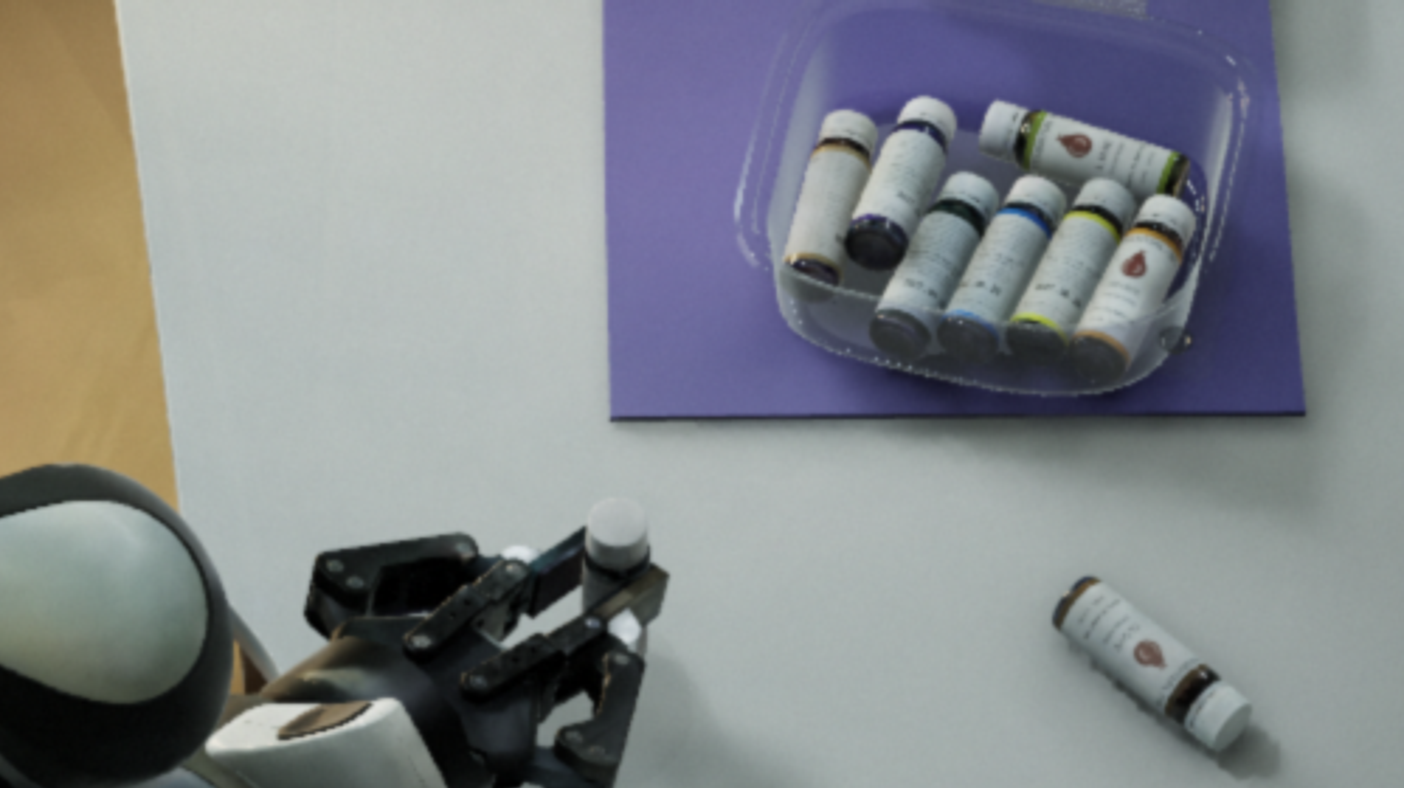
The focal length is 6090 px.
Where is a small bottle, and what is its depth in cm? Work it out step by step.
Pixel: (1095, 623)
Edges: (1064, 594), (1195, 697)
Size in pixels = √((1195 - 1064)² + (697 - 594)²) = 167 px
Real size ≈ 6.2 cm
Distance = focal length · real size / size in pixels = 6090 · 6.2 / 167 = 226.1 cm
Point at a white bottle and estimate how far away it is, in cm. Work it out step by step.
Pixel: (1053, 159)
Edges: (1018, 136), (1184, 187)
Size in pixels = √((1184 - 1018)² + (187 - 136)²) = 174 px
Real size ≈ 6.6 cm
Distance = focal length · real size / size in pixels = 6090 · 6.6 / 174 = 231.0 cm
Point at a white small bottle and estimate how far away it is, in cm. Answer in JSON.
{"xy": [938, 260], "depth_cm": 226.1}
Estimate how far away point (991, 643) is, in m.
2.196
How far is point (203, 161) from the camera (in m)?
2.323
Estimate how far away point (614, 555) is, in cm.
208.8
